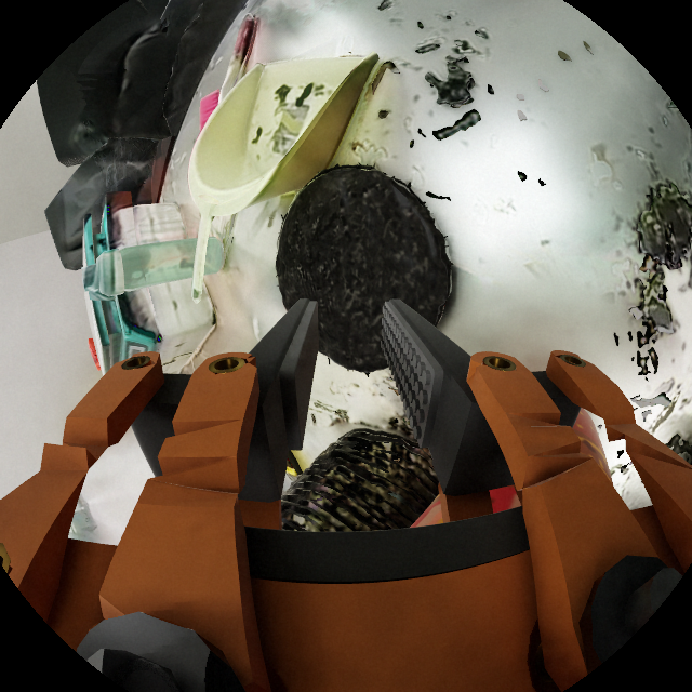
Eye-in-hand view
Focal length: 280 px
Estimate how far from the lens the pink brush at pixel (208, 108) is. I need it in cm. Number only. 31.2
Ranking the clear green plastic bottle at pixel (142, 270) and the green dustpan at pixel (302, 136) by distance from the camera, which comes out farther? clear green plastic bottle
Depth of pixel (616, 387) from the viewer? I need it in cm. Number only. 3.2
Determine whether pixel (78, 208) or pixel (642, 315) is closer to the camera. pixel (642, 315)
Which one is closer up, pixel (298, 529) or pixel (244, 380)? pixel (244, 380)
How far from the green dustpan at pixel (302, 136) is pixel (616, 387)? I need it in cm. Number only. 27.3
